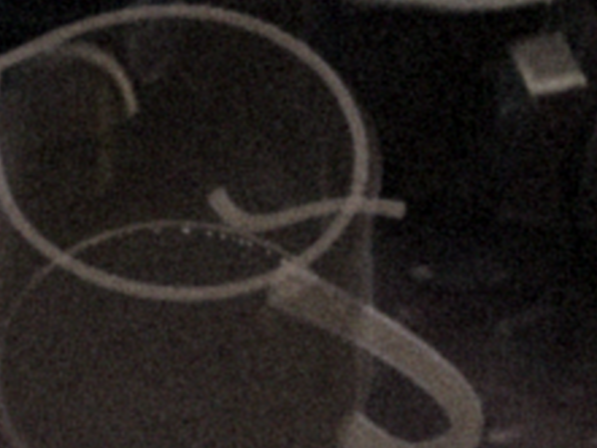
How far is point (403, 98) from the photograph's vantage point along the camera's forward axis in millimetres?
581

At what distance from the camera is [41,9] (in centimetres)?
57.8

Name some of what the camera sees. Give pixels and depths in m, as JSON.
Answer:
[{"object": "clear glass pitcher", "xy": [241, 300], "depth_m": 0.602}]

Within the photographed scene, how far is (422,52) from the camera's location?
565 millimetres

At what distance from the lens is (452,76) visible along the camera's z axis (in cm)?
57.1

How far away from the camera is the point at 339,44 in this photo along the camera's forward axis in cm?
58.3

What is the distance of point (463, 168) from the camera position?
1.976 ft

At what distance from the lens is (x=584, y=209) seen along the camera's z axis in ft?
2.035
